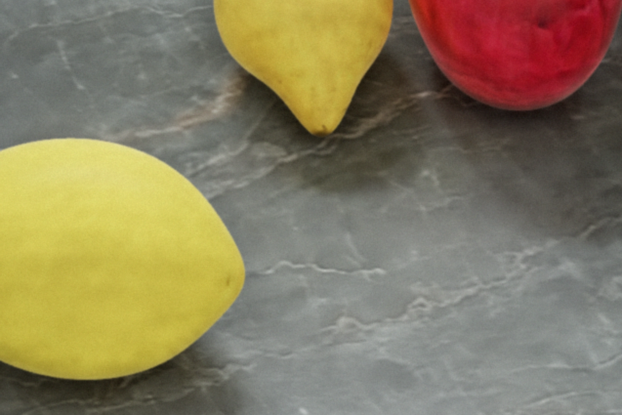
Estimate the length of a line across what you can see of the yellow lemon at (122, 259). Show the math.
Physical size: about 6.3 cm
Opposite edges: (122, 145), (122, 375)
Size in pixels = 375 - 145 = 230 px
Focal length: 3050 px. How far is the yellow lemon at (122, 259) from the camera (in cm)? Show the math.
Distance = focal length * physical size / size in pixels = 3050 * 6.3 / 230 = 83.5 cm
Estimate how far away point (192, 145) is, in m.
0.927
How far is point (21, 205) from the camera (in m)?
0.821
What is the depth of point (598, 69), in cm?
96.5
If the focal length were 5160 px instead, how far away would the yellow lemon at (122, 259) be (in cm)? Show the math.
Distance = focal length * physical size / size in pixels = 5160 * 6.3 / 230 = 141.3 cm
